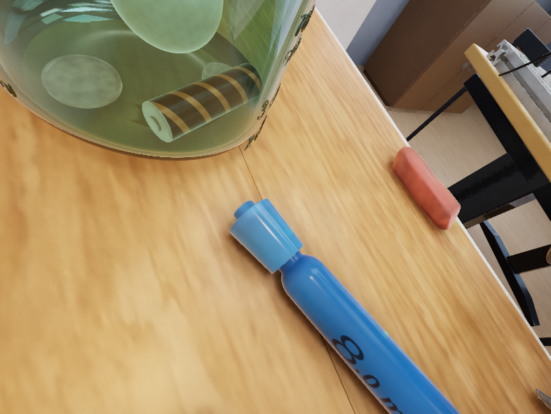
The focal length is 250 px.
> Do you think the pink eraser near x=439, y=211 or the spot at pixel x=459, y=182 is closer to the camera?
pink eraser near x=439, y=211
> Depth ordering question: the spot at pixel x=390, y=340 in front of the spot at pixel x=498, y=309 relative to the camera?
Yep.
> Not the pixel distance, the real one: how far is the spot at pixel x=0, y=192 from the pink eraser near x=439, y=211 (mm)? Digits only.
189
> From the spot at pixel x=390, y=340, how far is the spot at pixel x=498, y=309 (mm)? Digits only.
110
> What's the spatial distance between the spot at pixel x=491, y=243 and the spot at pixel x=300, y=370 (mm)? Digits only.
1779
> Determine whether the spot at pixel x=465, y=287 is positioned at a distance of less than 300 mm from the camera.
Yep.
